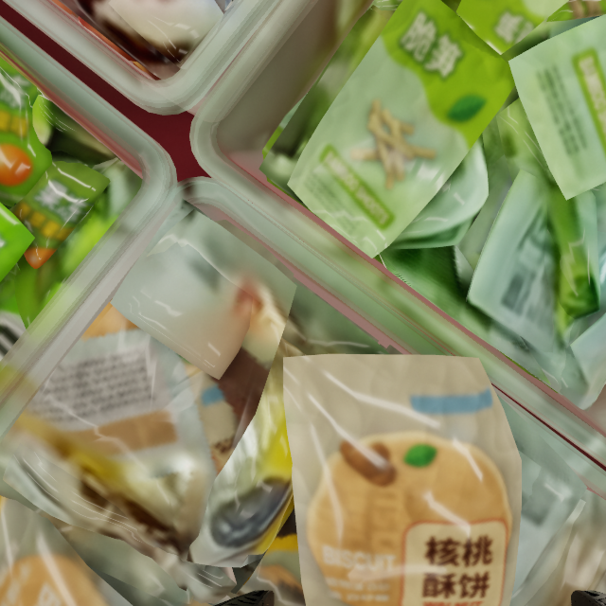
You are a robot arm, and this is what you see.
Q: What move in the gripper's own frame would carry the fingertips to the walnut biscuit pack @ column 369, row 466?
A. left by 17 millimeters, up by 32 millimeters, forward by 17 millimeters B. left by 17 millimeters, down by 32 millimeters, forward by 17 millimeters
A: A.
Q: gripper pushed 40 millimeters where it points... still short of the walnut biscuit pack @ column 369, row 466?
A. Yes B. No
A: B.
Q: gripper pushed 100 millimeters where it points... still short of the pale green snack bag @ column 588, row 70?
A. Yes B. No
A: B.
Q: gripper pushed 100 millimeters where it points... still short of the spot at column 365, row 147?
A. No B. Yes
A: A.
